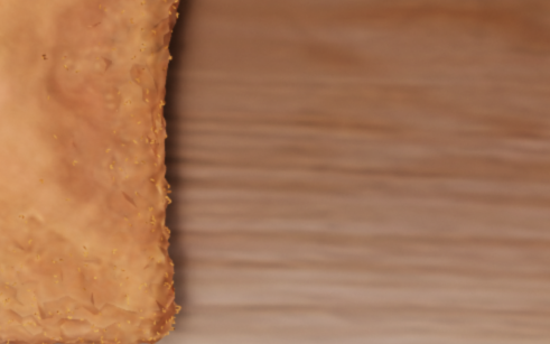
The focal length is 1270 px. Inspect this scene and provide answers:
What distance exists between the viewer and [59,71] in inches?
12.64

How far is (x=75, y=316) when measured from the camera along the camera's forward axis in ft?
1.07

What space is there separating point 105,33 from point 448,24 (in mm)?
88

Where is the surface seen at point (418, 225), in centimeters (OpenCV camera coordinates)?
(3.8, 1.4, 33.4)

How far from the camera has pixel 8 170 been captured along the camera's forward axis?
1.064 feet

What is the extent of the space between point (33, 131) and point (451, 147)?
108mm

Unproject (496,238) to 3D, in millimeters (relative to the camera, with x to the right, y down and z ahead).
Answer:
(59, 18, 334)

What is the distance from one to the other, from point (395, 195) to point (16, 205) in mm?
98

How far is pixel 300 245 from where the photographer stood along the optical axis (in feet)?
1.10

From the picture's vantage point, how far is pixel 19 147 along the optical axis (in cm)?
32.4

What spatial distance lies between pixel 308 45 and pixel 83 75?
0.190 feet

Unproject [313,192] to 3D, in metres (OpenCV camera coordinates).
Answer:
(0.010, 0.005, 0.333)

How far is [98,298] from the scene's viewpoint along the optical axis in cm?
32.6

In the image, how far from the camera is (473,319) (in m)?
0.34

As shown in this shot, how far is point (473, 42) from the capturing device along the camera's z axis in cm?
32.9

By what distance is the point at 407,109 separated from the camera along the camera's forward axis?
1.085ft

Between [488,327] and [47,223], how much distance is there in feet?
0.39
